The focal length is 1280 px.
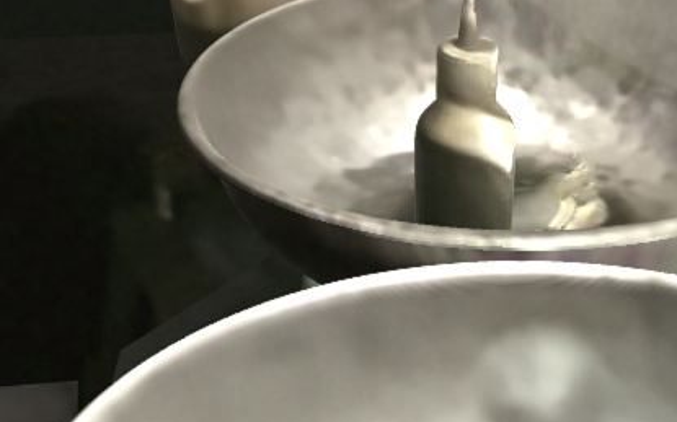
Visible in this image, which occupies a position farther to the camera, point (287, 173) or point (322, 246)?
point (287, 173)

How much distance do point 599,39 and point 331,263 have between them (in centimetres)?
28.1

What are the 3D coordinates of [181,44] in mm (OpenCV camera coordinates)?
(-102, -108, 827)

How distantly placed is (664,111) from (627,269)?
0.268 m

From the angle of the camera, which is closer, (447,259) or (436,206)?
(447,259)

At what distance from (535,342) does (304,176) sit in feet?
0.798

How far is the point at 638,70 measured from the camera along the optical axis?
72.7 cm

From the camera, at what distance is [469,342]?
0.476 metres

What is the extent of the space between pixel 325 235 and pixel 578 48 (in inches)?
11.19

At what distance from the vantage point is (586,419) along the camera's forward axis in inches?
18.71

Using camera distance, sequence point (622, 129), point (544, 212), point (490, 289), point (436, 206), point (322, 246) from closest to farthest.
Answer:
point (490, 289) < point (322, 246) < point (436, 206) < point (544, 212) < point (622, 129)

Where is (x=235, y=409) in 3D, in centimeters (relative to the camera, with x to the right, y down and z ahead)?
(-3.6, 6.9, 44.7)

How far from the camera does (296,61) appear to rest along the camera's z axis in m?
0.718

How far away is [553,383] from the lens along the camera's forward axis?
0.477 m

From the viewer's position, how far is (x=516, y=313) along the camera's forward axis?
0.474 metres

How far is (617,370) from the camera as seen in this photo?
1.549ft

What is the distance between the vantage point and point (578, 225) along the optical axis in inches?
25.92

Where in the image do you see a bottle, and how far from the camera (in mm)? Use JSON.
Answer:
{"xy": [455, 126], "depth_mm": 563}
